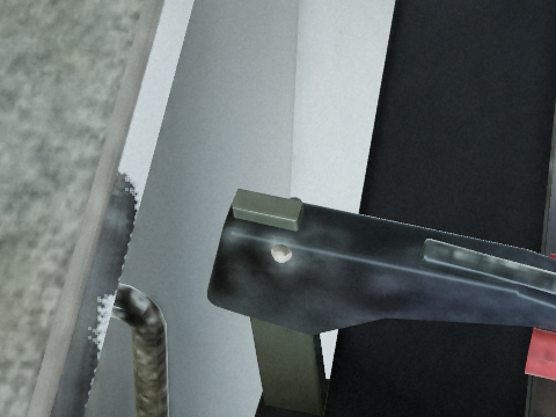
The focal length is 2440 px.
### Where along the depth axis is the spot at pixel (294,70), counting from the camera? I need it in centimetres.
about 105.0 cm

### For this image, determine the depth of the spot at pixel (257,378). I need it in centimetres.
about 108.0 cm

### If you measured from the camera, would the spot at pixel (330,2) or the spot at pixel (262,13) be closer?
the spot at pixel (262,13)

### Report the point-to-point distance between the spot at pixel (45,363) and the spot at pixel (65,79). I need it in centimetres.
about 6.4 cm

